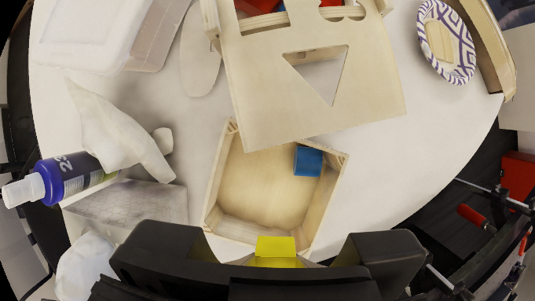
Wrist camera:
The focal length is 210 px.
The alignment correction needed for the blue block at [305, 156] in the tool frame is 3.3 cm to the right and 3.3 cm up.
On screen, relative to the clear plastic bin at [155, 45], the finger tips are lower.
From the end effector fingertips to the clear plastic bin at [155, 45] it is 25.3 cm.
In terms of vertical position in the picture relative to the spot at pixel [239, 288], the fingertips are further up.
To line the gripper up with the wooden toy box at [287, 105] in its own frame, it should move 1.1 cm to the right and 10.6 cm up.
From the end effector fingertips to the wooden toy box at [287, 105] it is 11.1 cm.
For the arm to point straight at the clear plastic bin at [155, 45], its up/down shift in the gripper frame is 17.3 cm up.
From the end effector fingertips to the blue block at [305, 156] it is 12.5 cm.
